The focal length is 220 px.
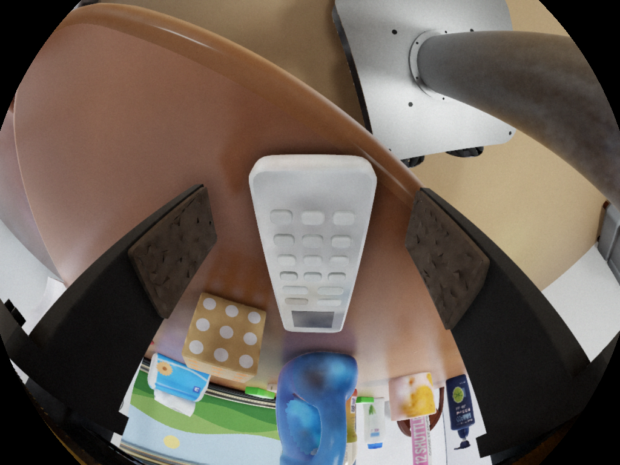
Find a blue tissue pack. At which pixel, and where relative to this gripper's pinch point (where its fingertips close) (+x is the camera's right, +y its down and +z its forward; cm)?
(171, 387), offset (-31.5, 35.9, 27.3)

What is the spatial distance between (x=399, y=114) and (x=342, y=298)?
52.3cm

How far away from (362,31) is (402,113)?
0.739ft

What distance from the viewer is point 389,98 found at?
45.1 centimetres

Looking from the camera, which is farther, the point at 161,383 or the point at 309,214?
the point at 161,383

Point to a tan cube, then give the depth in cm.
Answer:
[226,326], 14.7 cm

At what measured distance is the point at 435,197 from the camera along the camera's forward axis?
0.07 m

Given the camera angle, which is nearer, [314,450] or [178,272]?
[178,272]

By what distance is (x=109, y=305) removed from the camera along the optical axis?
3.4 cm

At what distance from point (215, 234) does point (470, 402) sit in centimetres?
76.8

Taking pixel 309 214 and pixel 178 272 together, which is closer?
pixel 178 272

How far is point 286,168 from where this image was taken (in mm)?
73

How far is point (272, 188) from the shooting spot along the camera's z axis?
0.256 ft

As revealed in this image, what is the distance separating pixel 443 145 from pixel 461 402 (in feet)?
2.44

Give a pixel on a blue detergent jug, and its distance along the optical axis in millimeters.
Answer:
(334, 377), 208 millimeters

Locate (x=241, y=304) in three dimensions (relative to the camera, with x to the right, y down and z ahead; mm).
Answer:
(-54, 56, 165)

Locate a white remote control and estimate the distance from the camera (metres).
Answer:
(332, 207), 0.083 metres

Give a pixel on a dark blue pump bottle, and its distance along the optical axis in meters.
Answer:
(461,408), 0.397 meters

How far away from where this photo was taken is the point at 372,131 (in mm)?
512

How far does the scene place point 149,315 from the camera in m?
0.05

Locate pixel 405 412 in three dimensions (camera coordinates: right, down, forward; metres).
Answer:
(0.182, 0.343, 0.304)

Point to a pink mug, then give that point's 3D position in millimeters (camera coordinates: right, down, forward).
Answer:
(404, 399), at (183, 324, 323)

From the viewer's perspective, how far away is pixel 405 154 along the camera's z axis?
1.793ft
